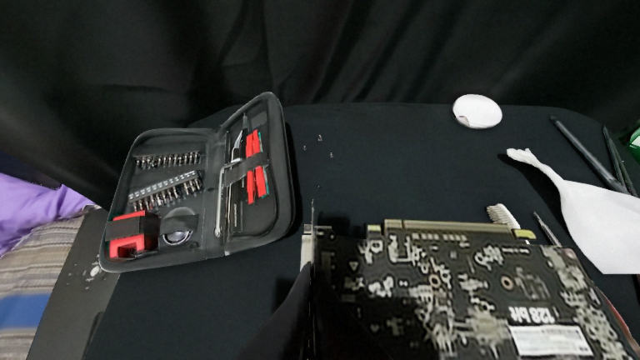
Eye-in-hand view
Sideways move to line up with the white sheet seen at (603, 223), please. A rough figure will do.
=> 12 inches right.
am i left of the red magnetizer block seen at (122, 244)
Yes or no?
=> No.
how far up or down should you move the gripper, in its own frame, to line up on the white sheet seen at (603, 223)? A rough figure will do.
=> 1 inch down.
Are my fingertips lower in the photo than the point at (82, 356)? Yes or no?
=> No.
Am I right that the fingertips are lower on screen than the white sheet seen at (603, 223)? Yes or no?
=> Yes.
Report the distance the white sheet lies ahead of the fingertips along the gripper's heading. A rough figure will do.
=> Roughly 3 inches.
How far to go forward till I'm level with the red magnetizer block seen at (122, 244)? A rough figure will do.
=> Roughly 3 inches.
